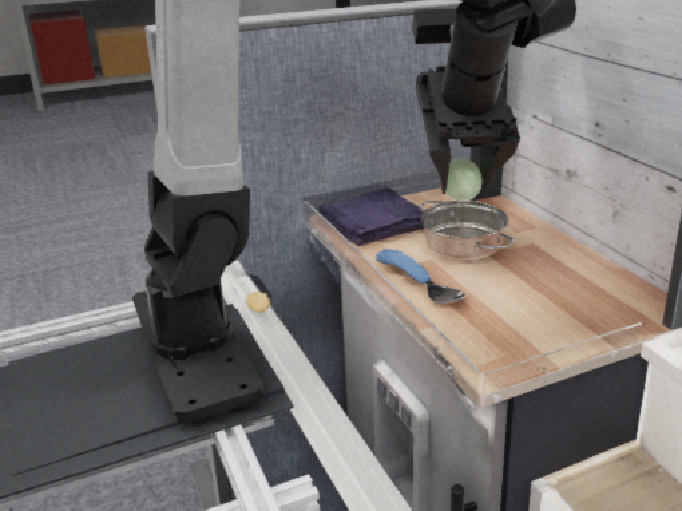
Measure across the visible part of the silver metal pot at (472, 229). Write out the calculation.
Physical size ≈ 8.7 cm
Edges: (424, 230), (504, 230)
Size in the image = 504 - 424 = 80 px
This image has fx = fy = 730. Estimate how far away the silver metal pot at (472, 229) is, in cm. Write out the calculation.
Depth = focal length · physical size / size in the image = 730 · 8.7 / 80 = 79.4 cm
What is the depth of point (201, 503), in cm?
126.8
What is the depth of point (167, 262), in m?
0.61
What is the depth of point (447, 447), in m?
0.71
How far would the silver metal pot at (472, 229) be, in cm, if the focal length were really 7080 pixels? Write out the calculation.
Depth = focal length · physical size / size in the image = 7080 · 8.7 / 80 = 769.9 cm
